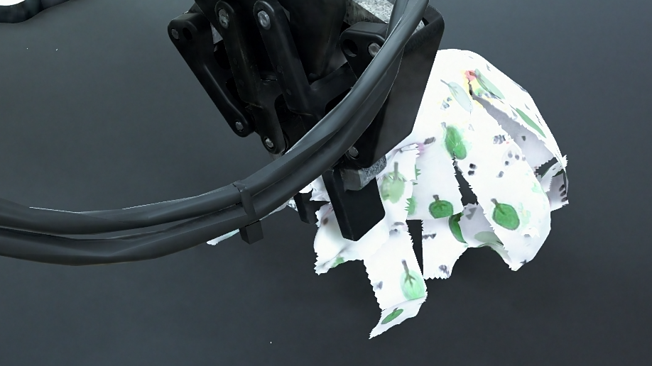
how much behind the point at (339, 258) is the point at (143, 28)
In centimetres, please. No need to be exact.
About 32 cm.
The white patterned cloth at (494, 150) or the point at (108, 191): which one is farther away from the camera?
The point at (108, 191).
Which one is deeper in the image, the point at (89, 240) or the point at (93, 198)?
The point at (93, 198).
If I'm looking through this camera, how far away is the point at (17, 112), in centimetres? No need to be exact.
About 55 cm.
